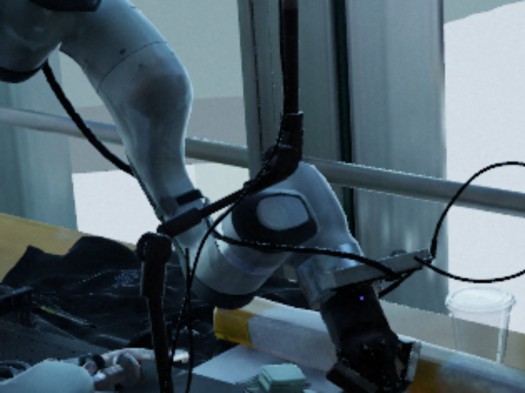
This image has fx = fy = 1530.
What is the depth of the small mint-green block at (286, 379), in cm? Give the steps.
Physical size: about 6.0 cm
Edge pixels: (260, 379), (306, 379)
Apparent size = 306 - 260 = 46 px
Distance = focal length * physical size / apparent size = 1530 * 6.0 / 46 = 199.6 cm
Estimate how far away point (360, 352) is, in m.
1.866
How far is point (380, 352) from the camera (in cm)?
187.3
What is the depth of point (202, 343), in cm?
220.6
